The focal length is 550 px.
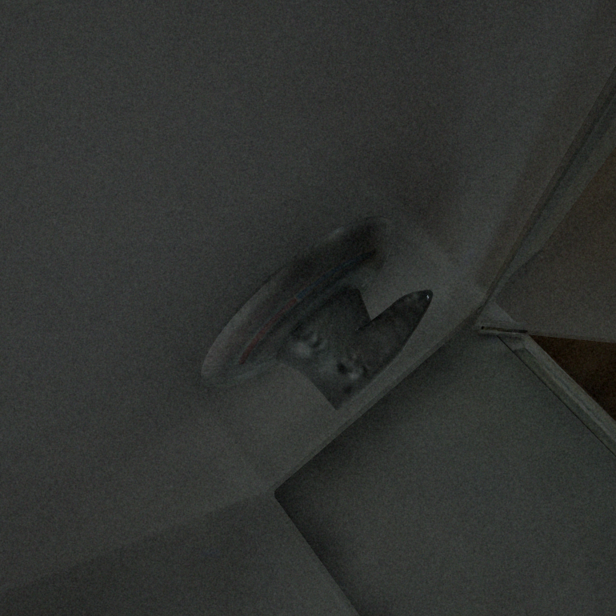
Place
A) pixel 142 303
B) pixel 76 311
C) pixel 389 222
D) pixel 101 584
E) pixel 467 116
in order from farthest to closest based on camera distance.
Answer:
1. pixel 101 584
2. pixel 389 222
3. pixel 467 116
4. pixel 142 303
5. pixel 76 311

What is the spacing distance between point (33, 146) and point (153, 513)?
0.574 meters

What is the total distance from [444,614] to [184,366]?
1183mm

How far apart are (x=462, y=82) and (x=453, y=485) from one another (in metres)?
1.184

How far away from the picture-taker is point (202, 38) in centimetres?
14.9

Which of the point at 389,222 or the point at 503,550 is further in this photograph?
the point at 503,550

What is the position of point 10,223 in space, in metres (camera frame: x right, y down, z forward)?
(-0.086, -0.025, 0.156)

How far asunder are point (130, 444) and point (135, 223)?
0.237 meters

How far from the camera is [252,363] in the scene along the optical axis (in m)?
0.368

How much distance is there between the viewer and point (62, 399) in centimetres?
26.4

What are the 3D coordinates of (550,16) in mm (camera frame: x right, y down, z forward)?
(133, -160, 294)

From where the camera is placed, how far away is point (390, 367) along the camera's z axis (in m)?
0.388

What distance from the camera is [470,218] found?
547 mm

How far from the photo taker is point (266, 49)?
0.169 m

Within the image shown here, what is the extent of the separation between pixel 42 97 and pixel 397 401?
4.282ft

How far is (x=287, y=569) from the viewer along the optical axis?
44.57 inches

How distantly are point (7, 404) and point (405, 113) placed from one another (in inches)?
8.93

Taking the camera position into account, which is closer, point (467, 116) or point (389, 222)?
point (467, 116)

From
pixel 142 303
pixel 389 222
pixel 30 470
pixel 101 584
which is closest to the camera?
pixel 142 303

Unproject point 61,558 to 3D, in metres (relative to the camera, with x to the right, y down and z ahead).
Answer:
(-0.226, 0.229, 0.510)

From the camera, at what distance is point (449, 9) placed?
0.221 metres

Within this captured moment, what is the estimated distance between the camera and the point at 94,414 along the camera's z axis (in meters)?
0.303

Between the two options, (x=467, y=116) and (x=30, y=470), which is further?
(x=467, y=116)
